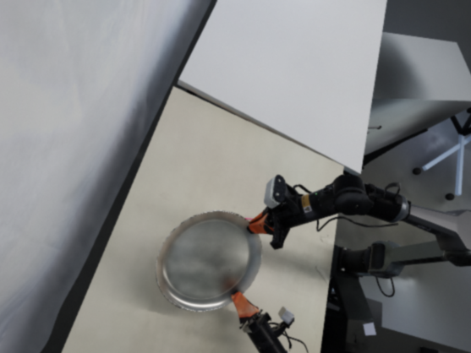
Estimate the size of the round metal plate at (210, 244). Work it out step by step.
Actual size ≈ 24.7 cm
Edge pixels: (163, 295), (248, 230)
Size in pixels = sqrt((248 - 163)^2 + (295 - 230)^2) = 107 px
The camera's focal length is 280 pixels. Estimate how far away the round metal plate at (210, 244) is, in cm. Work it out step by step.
Distance from the camera = focal length * actual size / size in pixels = 280 * 24.7 / 107 = 64.6 cm
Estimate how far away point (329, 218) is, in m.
1.001
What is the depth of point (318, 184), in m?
1.026
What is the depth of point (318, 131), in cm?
108.6
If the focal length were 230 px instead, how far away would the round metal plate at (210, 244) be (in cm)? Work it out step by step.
Distance from the camera = focal length * actual size / size in pixels = 230 * 24.7 / 107 = 53.1 cm
